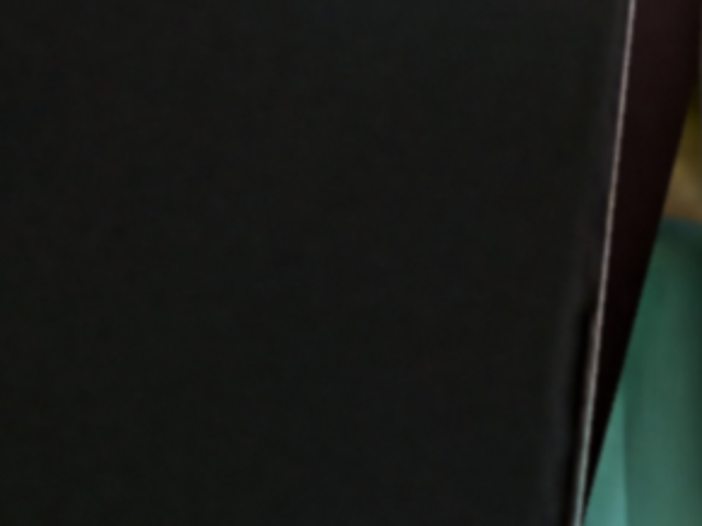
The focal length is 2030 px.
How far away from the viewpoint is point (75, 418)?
0.168 meters

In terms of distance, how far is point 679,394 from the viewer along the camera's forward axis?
0.596ft

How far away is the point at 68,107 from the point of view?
185mm

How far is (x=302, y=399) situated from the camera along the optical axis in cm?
16.6

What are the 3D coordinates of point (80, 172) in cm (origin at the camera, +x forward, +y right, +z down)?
(18.1, -2.4, -0.8)

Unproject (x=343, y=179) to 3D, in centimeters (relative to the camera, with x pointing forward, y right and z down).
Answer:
(17.7, -0.1, -0.7)

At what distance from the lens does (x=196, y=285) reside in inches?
6.83

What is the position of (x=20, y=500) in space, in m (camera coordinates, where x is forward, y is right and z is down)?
(0.165, -0.027, 0.020)

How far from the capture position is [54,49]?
189mm

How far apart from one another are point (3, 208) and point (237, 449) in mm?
33

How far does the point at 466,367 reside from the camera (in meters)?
0.166

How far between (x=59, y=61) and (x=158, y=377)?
3.6 cm

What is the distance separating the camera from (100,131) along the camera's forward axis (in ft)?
0.601

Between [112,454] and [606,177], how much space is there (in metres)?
0.048

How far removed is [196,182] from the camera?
0.587ft
